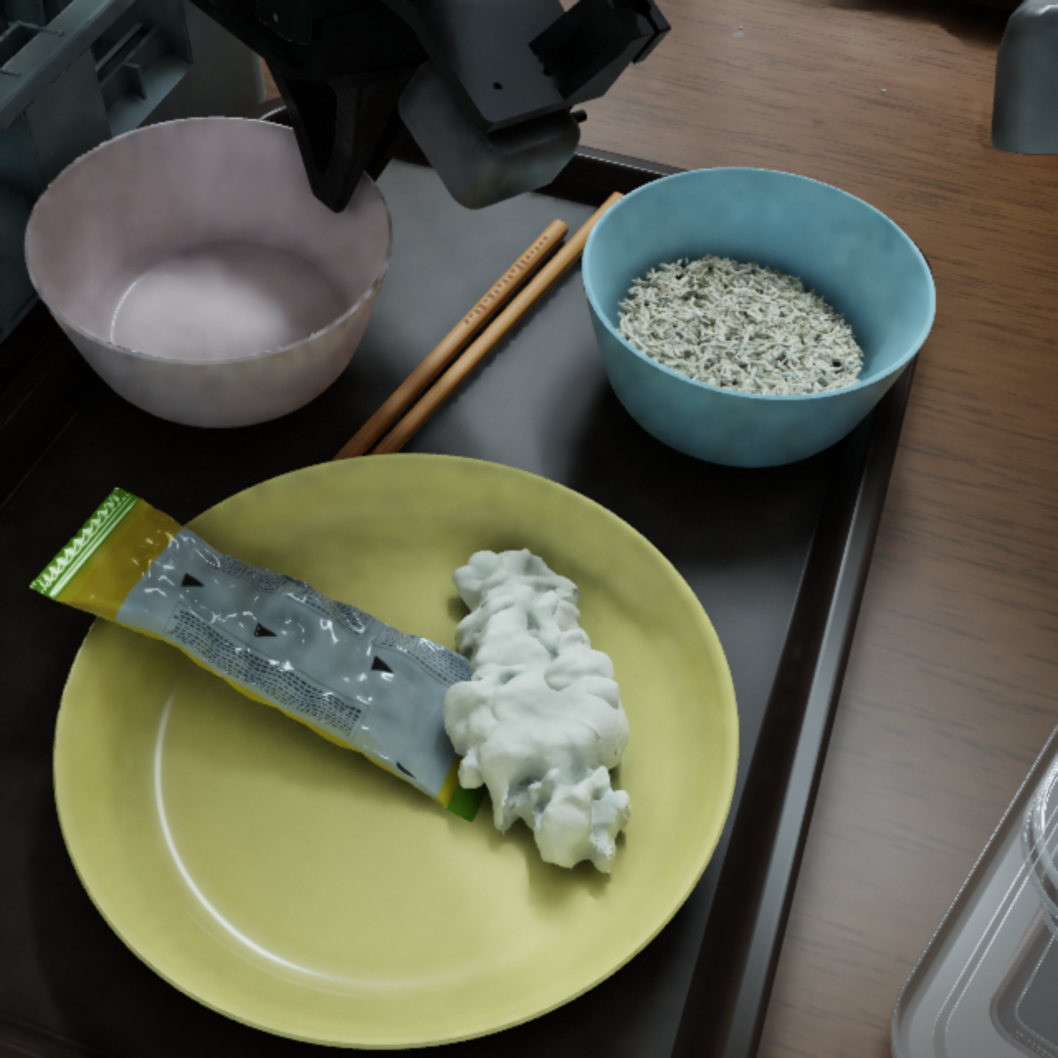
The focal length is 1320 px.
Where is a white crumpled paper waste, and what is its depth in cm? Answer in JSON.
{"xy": [528, 658], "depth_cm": 37.7}
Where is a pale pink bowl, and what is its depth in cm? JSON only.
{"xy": [154, 228], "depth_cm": 48.7}
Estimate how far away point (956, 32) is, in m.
0.657
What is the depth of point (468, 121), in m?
0.371
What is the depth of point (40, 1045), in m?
0.322
